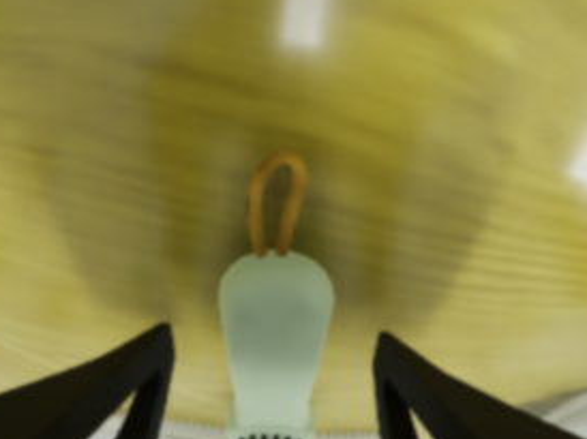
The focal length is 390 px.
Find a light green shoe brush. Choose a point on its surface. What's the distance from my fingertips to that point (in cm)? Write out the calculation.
Where the fingertips would meet: pixel (273, 345), depth ≈ 11.1 cm
Light green shoe brush: pixel (266, 292), depth ≈ 8.1 cm
Ahead = object depth - fingertip depth = 8.1 - 11.1 = -3.0 cm
Right of the fingertips ≈ -0.1 cm
Down from the fingertips ≈ -2.5 cm
Straight-line distance = √(ahead² + right² + down²) = √((-3.0)² + (-0.1)² + (-2.5)²) = 3.9 cm
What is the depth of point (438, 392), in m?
0.065
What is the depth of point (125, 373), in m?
0.075
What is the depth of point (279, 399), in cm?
12.0
